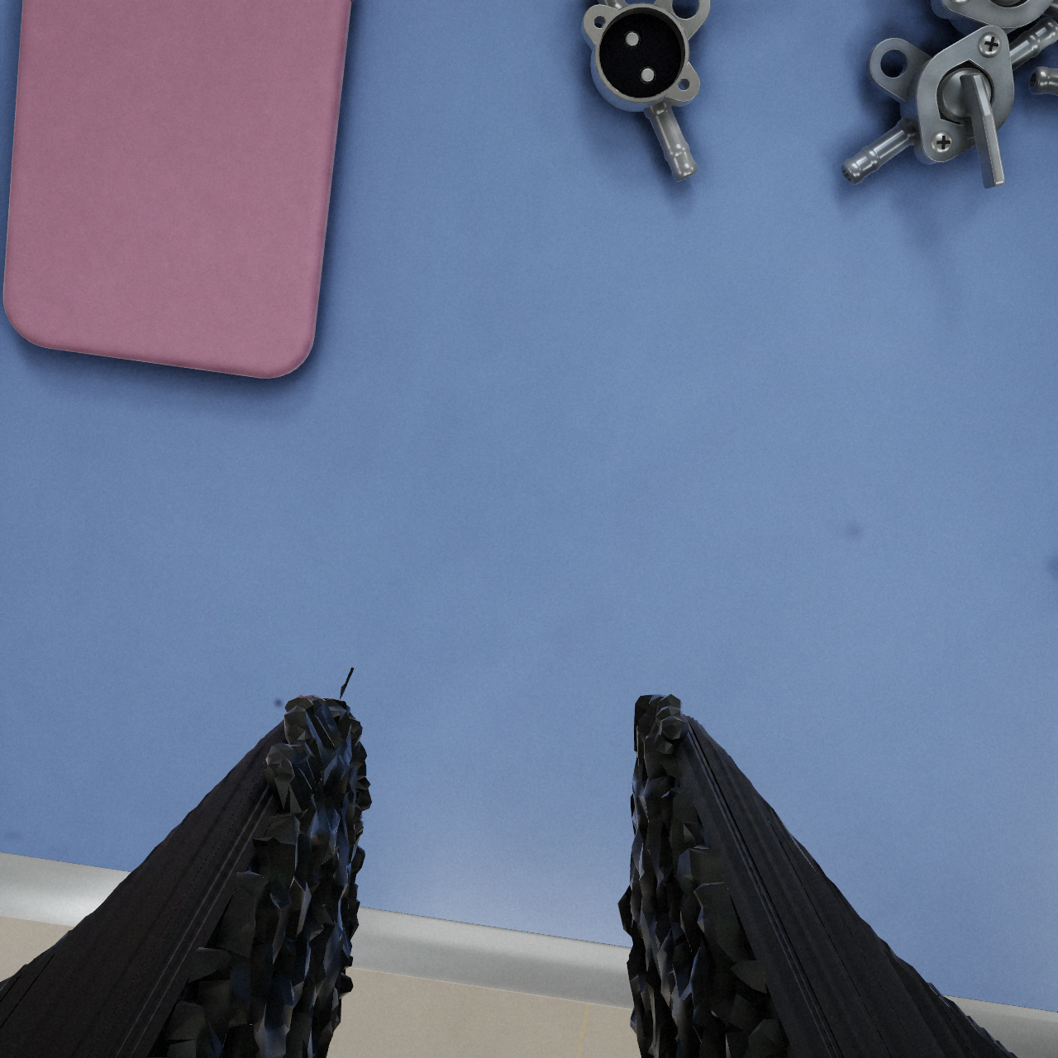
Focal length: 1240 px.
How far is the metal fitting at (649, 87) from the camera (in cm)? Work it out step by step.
Physical size ≈ 2.4 cm
Edge pixels: (594, 83), (698, 91)
Apparent size = √((698 - 594)² + (91 - 83)²) = 104 px
Distance = focal length × physical size / apparent size = 1240 × 2.4 / 104 = 28.6 cm
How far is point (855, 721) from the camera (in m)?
0.313
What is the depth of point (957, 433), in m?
0.301
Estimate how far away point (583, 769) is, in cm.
31.4
